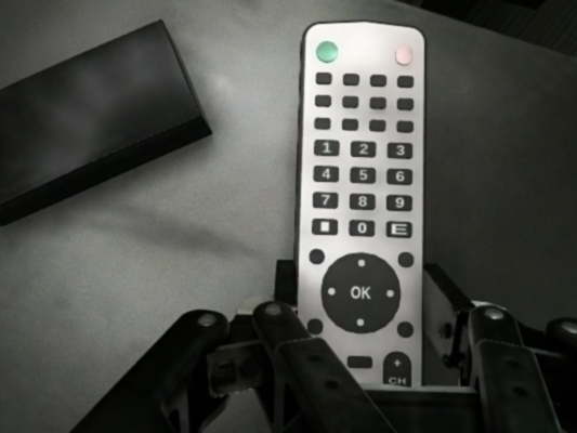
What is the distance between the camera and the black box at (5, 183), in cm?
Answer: About 20.1 cm from the camera.
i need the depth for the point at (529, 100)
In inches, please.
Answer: Estimated at 9.4 in.
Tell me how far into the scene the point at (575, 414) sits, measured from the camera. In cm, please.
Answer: Somewhere near 11.8 cm.
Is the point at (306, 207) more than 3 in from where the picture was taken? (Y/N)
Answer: Y
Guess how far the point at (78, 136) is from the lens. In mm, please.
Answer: Approximately 203 mm.
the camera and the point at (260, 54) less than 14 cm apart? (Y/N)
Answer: N
